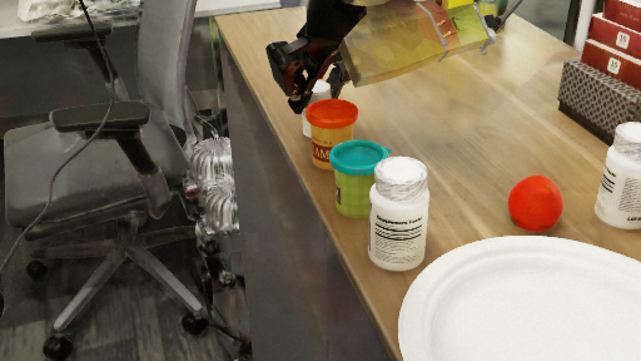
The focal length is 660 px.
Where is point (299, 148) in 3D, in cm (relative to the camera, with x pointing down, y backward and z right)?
(-3.4, -69.9, -2.2)

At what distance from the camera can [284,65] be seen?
1.985 ft

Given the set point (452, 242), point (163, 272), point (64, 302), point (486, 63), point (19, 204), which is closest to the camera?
point (452, 242)

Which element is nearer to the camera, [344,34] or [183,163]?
[344,34]

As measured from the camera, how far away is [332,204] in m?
0.609

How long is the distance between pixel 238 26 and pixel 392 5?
51.5 cm

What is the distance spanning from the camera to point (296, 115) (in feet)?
2.505

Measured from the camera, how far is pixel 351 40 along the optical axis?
20.25 inches

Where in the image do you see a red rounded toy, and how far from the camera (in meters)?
(543, 206), 0.548 meters

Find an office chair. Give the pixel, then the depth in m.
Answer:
[98,189], 1.628 m

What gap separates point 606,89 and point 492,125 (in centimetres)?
12.1

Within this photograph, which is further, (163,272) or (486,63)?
(163,272)

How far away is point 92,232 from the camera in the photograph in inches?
93.33

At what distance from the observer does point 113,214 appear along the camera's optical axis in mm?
1668

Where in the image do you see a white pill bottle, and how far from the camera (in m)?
[407, 246], 0.513 m

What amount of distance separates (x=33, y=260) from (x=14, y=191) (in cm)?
69.1

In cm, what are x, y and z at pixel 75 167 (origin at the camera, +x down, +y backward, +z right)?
(-3.4, -172.7, -63.6)

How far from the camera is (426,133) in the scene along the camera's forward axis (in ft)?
2.368

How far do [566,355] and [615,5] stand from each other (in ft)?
1.301

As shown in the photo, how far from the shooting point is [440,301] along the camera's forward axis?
19.11 inches
